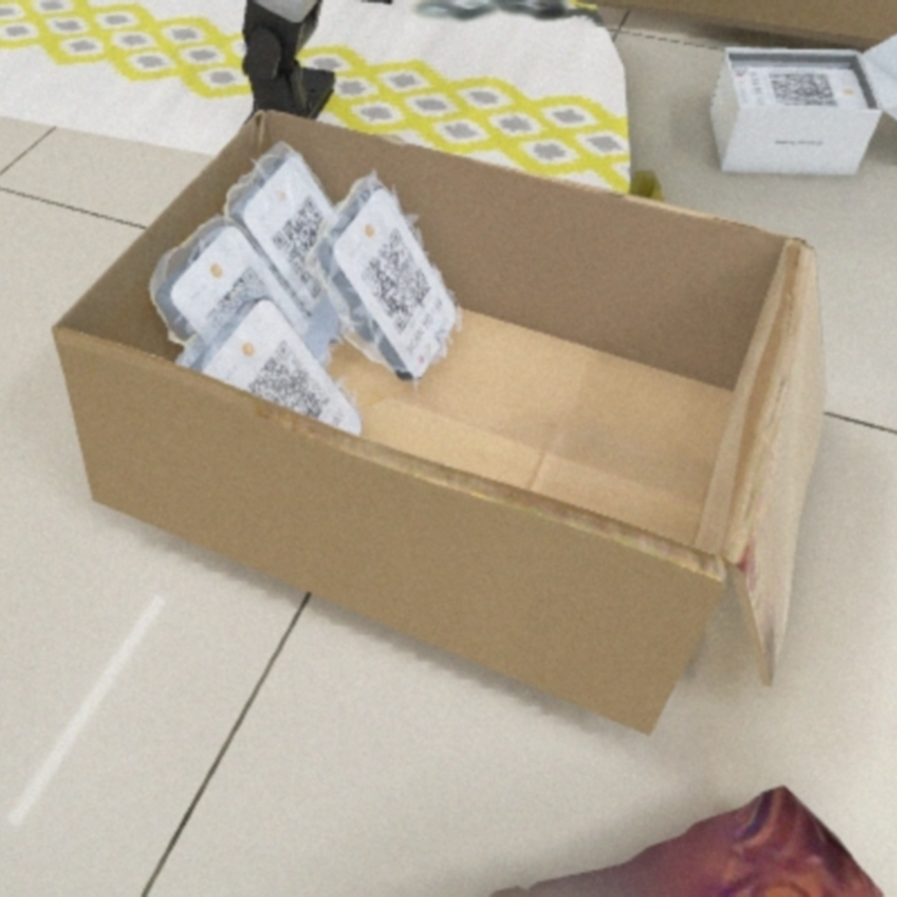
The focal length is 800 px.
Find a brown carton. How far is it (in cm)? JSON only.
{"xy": [644, 341], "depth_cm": 72.0}
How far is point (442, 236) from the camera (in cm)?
72.9
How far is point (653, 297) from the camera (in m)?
0.68
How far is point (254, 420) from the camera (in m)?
0.51
